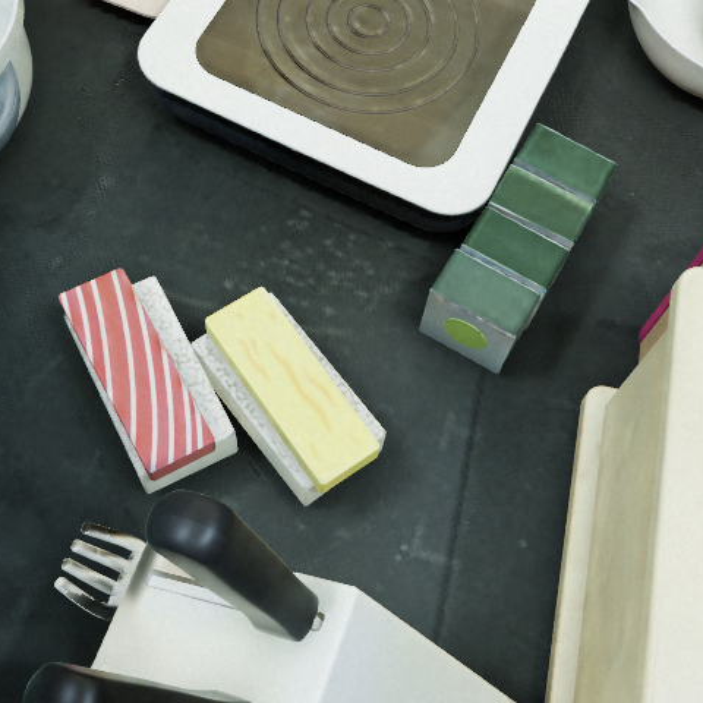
Input: Could you work out the distance between the green rectangular block at 548,204 and the black handled knife at 218,542?
Output: 24.1cm
Input: Give your best guess for how wide the green block at 475,324 is.
Output: 3.7cm
Input: Check the length of the green rectangular block at 548,204.
Output: 3.6cm
